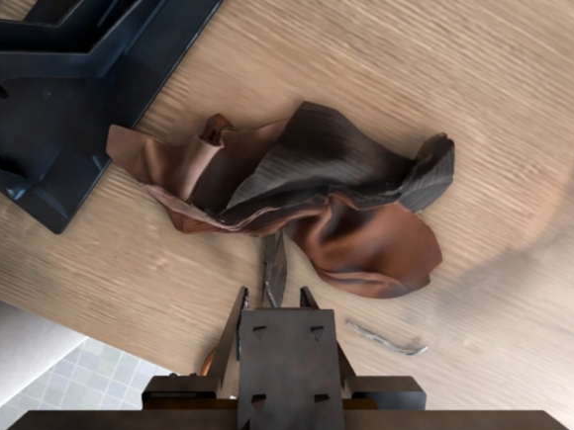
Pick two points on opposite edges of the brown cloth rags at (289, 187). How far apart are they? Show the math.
Physical size ≈ 27.4 cm
Edges: (106, 146), (421, 218)
Size in pixels = √((421 - 106)² + (218 - 146)²) = 323 px
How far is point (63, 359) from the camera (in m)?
1.025
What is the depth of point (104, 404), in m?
1.061
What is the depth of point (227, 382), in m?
0.088
